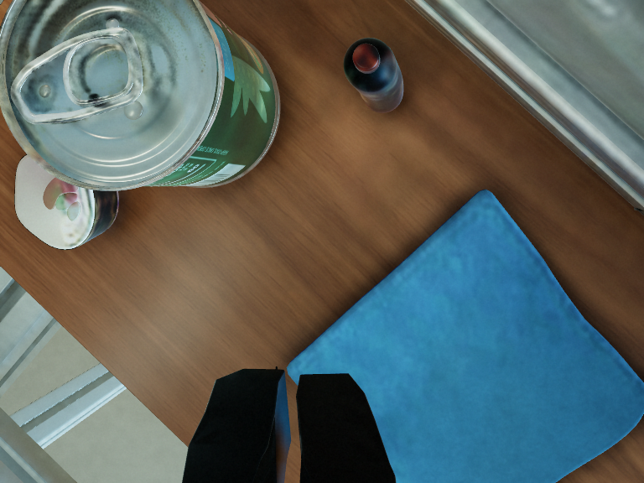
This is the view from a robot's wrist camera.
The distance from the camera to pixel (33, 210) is 23.4cm.
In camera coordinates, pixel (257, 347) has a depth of 25.8cm.
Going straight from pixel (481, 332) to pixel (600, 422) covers 5.7cm.
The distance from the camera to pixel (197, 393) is 26.4cm.
